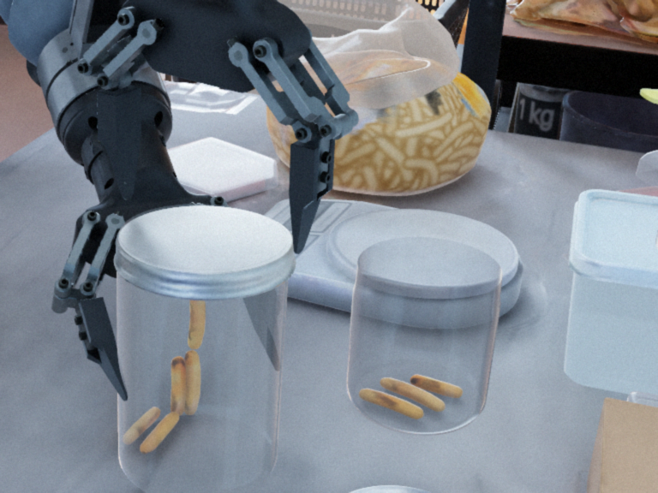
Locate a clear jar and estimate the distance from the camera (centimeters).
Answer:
(412, 331), 62.1 centimeters

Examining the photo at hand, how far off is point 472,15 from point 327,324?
528 millimetres

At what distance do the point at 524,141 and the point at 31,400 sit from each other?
667 millimetres

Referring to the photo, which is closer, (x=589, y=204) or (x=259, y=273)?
(x=259, y=273)

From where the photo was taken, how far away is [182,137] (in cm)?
109.7

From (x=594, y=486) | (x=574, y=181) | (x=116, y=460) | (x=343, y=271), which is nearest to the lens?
(x=594, y=486)

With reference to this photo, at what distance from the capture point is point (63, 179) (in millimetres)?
977

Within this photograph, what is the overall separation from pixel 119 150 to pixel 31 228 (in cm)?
34.6

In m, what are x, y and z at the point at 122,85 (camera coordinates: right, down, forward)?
(-0.105, -0.082, 0.554)

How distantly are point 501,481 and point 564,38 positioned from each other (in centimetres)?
68.2

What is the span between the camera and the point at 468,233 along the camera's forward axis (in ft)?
2.798

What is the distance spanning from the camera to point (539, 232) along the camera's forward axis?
951mm

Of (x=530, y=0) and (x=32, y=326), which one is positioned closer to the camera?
(x=32, y=326)

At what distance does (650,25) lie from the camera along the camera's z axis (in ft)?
3.870

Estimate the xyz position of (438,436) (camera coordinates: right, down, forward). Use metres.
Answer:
(0.066, 0.115, 0.661)

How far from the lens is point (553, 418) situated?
0.689 metres

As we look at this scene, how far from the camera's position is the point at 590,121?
1568mm

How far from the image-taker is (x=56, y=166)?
3.291ft
